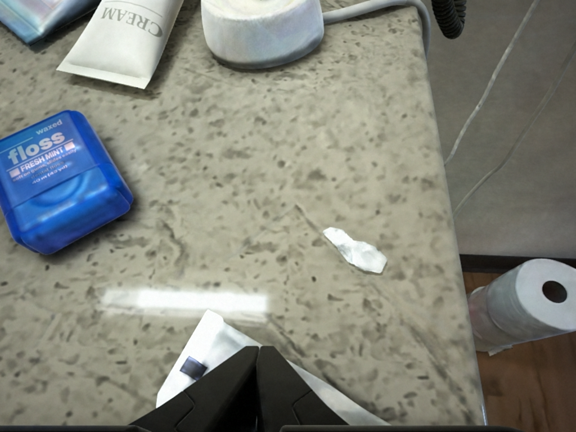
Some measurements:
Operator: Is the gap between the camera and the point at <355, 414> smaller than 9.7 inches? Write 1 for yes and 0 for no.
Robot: 1
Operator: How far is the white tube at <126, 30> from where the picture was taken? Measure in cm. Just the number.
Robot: 17.2
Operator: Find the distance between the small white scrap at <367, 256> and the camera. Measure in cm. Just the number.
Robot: 13.7
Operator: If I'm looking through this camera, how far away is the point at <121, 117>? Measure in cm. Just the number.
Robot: 17.1
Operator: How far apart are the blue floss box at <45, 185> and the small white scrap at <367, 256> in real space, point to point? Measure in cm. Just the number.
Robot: 12.1
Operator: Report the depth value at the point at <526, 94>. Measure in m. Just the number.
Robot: 0.461
